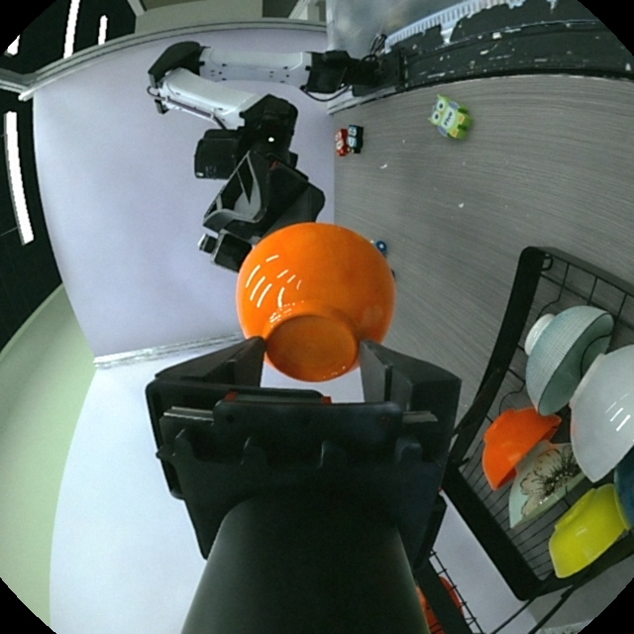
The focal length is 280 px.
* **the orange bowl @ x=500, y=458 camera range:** 9 inches
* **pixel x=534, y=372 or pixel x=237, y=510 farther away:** Pixel x=534, y=372
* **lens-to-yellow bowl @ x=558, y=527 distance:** 6 inches
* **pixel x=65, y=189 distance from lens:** 22 inches
